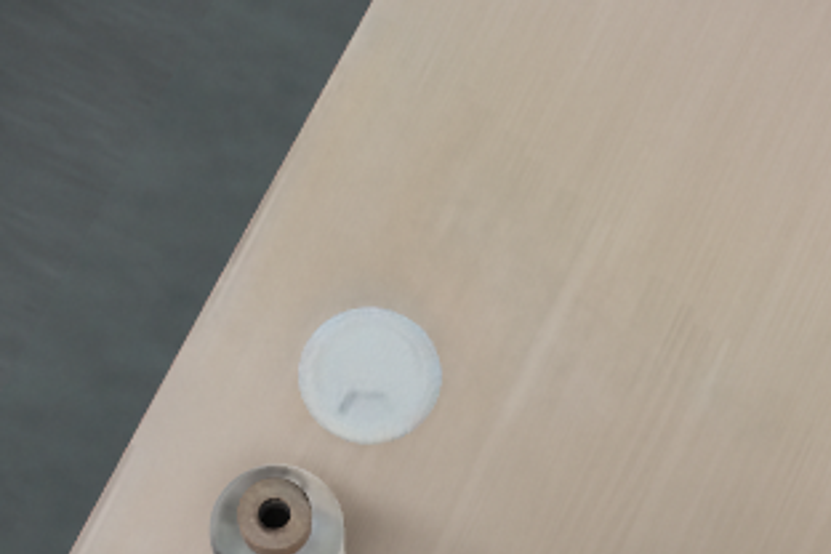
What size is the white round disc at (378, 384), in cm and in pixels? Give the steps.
Actual span ~ 7.9 cm
Edges: (319, 326), (419, 425)
Apparent span = sqrt((419 - 319)**2 + (425 - 326)**2) = 141 px
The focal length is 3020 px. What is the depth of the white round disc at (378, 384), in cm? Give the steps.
Distance from the camera = focal length * actual span / apparent span = 3020 * 7.9 / 141 = 169.2 cm
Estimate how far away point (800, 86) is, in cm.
174.4
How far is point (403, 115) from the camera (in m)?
1.715
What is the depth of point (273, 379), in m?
1.671
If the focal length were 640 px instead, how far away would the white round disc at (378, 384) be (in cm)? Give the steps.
Distance from the camera = focal length * actual span / apparent span = 640 * 7.9 / 141 = 35.9 cm
